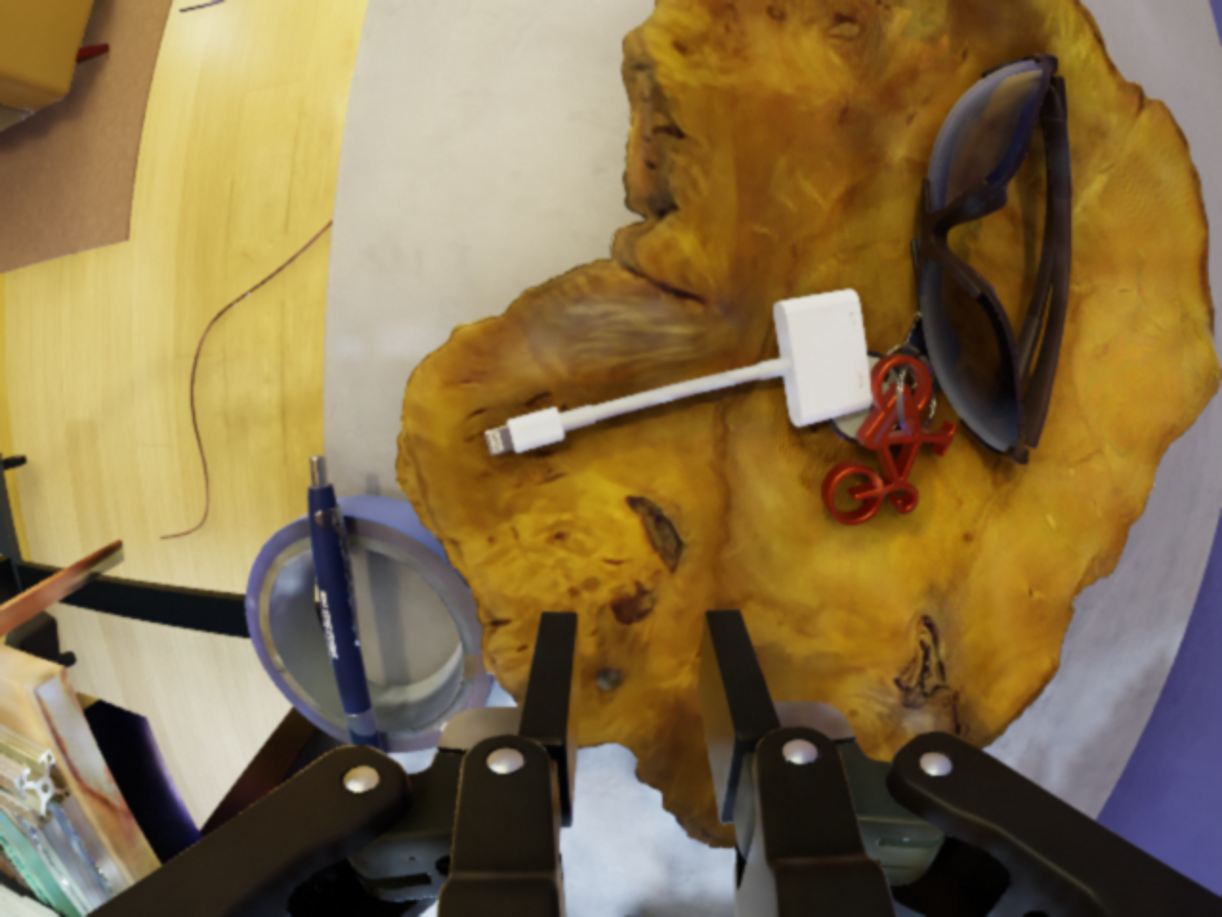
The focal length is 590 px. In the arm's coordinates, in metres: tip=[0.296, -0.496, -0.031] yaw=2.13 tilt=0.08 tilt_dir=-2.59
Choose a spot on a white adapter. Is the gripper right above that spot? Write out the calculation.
White adapter: at (827, 365)
Going straight down, the gripper lands at: (631, 560)
Gap right in the image ≈ 0.058 m
Gap up in the image ≈ 0.056 m
Image right, in the arm's axes = (cos(yaw), sin(yaw)) = (cos(2.13), sin(2.13)) = (-0.531, 0.848)
Image up, in the arm's axes = (-sin(yaw), cos(yaw)) = (-0.848, -0.531)
Move = gap right × image right + gap up × image up = 0.058 × (-0.531, 0.848) + 0.056 × (-0.848, -0.531) = (-0.078, 0.019) m
Goal = tip + move = (0.296, -0.496) + (-0.078, 0.019) = (0.218, -0.477) m
Distance to move = √((-0.078)² + 0.019²) = 0.080 m
Lined up (within 0.02 m)? 0.080 ≥ 0.02, so no
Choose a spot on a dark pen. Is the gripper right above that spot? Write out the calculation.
Dark pen: at (337, 619)
Going straight down, the gripper lands at: (631, 560)
Gap right in the image ≈ -0.092 m
Gap up in the image ≈ -0.023 m
Image right, in the arm's axes = (cos(yaw), sin(yaw)) = (cos(2.13), sin(2.13)) = (-0.531, 0.848)
Image up, in the arm's axes = (-sin(yaw), cos(yaw)) = (-0.848, -0.531)
Move = gap right × image right + gap up × image up = -0.092 × (-0.531, 0.848) + (-0.023) × (-0.848, -0.531) = (0.068, -0.066) m
Goal = tip + move = (0.296, -0.496) + (0.068, -0.066) = (0.364, -0.562) m
Distance to move = √(0.068² + (-0.066)²) = 0.095 m
Lined up (within 0.02 m)? 0.095 ≥ 0.02, so no
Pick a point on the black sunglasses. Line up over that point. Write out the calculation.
Black sunglasses: at (961, 314)
Going straight down, the gripper lands at: (631, 560)
Gap right in the image ≈ 0.095 m
Gap up in the image ≈ 0.073 m
Image right, in the arm's axes = (cos(yaw), sin(yaw)) = (cos(2.13), sin(2.13)) = (-0.531, 0.848)
Image up, in the arm's axes = (-sin(yaw), cos(yaw)) = (-0.848, -0.531)
Move = gap right × image right + gap up × image up = 0.095 × (-0.531, 0.848) + 0.073 × (-0.848, -0.531) = (-0.112, 0.042) m
Goal = tip + move = (0.296, -0.496) + (-0.112, 0.042) = (0.184, -0.454) m
Distance to move = √((-0.112)² + 0.042²) = 0.120 m
Lined up before the move (within 0.02 m)? 0.120 ≥ 0.02, so no
